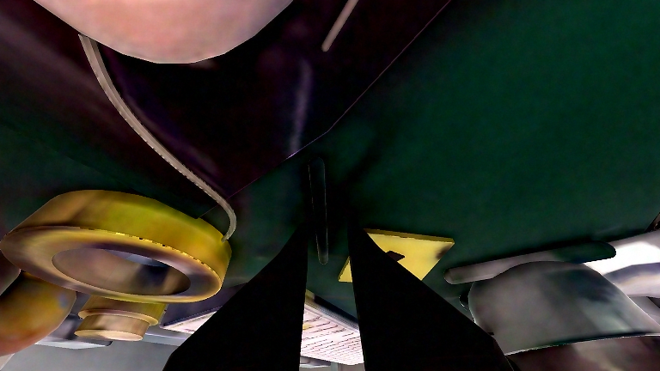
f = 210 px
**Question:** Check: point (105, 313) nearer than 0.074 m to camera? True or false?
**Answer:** false

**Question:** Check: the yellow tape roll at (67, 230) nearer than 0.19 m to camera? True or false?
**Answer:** true

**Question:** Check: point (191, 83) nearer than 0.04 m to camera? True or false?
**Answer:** false

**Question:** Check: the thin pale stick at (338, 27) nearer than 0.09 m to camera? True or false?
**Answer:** true

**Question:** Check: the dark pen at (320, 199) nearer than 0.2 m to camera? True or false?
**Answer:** true

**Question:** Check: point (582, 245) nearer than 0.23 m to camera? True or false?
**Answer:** true

